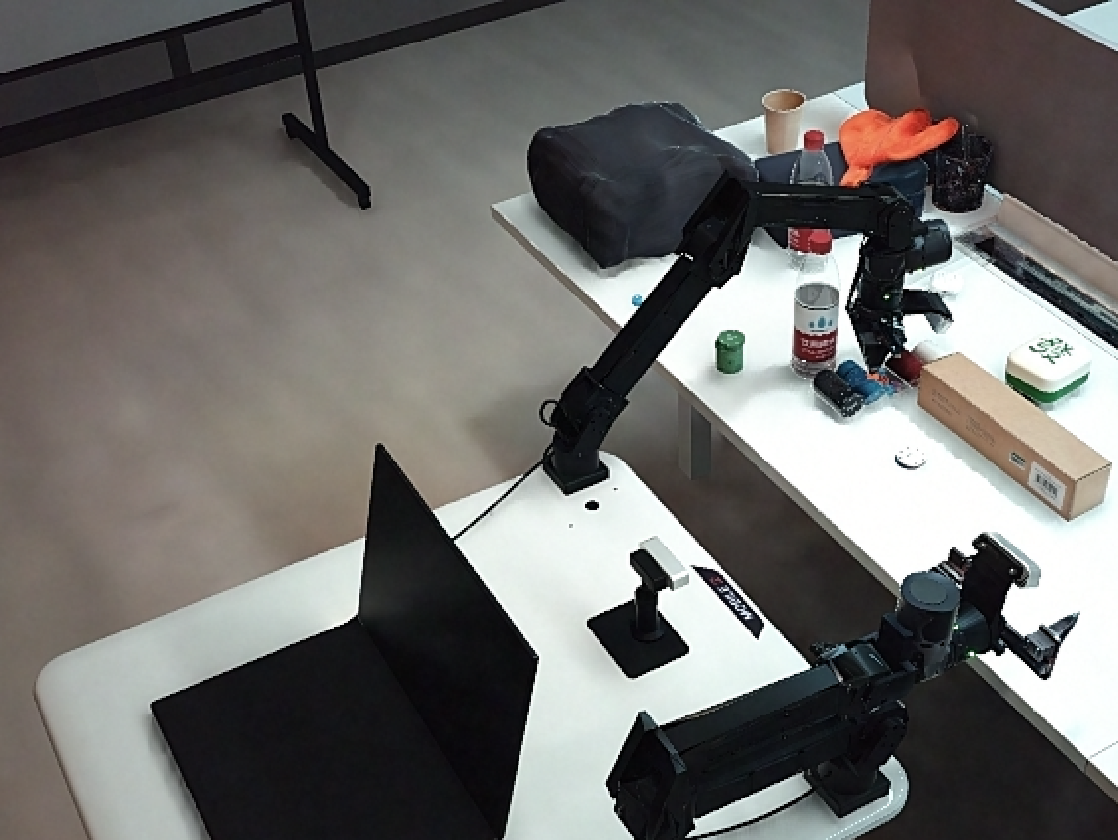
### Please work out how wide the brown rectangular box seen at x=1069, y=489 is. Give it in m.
Maybe 0.09 m.

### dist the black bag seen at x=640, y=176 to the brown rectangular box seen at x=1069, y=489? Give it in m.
roughly 0.83 m

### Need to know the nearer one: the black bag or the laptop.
The laptop is closer.

